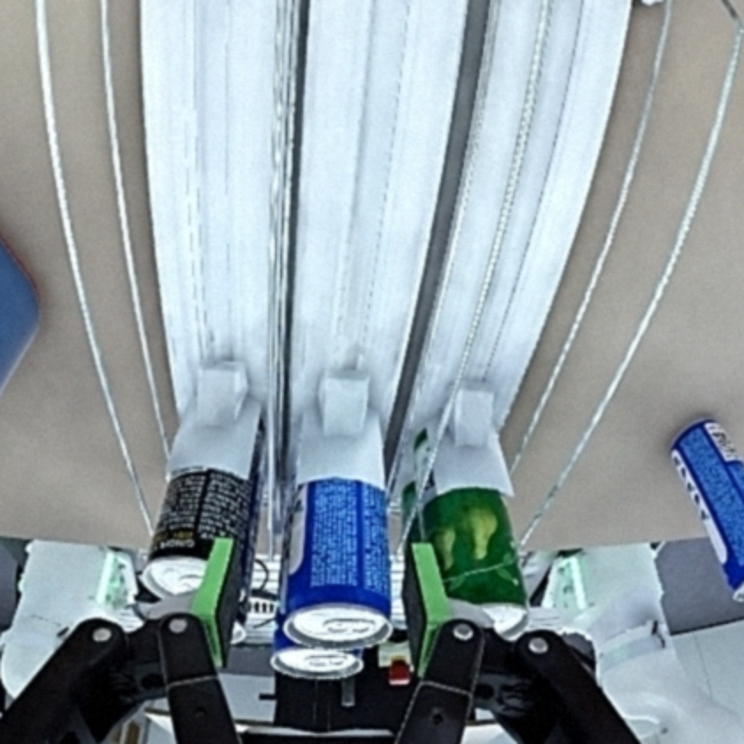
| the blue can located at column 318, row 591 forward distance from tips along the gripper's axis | 3.7 cm |
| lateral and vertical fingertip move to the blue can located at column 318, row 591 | left: 0.2 cm; down: 4.6 cm |
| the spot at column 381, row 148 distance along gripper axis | 9.8 cm |
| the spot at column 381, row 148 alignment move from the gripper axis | right: 2.4 cm; up: 14.2 cm |
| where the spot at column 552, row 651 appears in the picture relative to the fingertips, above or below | below |
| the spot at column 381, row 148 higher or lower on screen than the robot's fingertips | higher |
